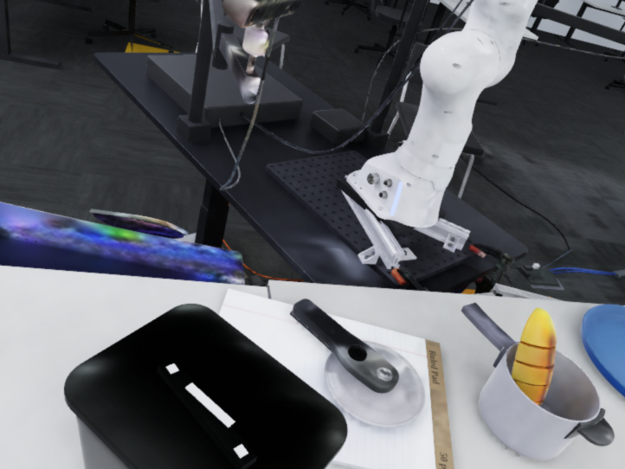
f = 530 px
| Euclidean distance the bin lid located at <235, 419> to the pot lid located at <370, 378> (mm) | 271 |
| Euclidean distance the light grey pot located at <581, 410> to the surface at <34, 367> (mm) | 637 |
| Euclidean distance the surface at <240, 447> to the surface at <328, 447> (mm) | 68 |
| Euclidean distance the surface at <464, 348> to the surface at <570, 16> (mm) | 917 |
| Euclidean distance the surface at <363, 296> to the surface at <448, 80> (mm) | 392 |
